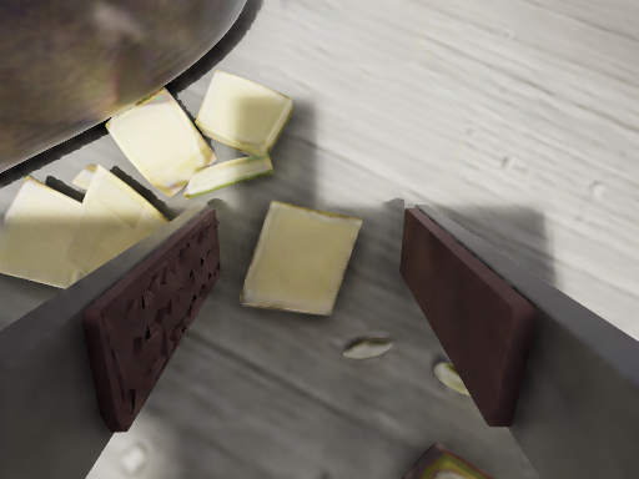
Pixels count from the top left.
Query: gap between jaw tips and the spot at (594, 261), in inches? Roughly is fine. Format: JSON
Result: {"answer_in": 4}
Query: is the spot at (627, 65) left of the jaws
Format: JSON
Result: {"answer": false}
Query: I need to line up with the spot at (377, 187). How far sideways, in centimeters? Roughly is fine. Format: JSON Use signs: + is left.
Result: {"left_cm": -2}
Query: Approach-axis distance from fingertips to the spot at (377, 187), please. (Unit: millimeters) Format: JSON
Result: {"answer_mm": 24}
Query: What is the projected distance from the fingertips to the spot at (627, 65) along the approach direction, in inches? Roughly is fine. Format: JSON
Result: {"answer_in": 2}
